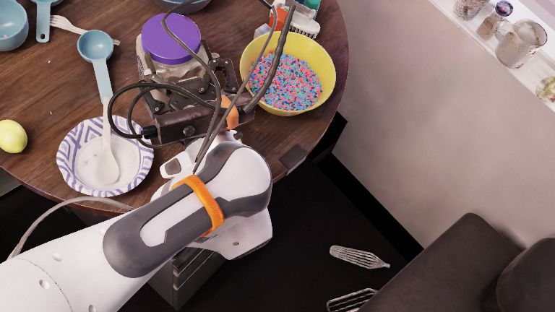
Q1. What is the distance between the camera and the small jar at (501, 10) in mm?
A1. 1375 millimetres.

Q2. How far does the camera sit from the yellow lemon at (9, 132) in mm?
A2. 895 millimetres.

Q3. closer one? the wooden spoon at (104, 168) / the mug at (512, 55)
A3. The wooden spoon.

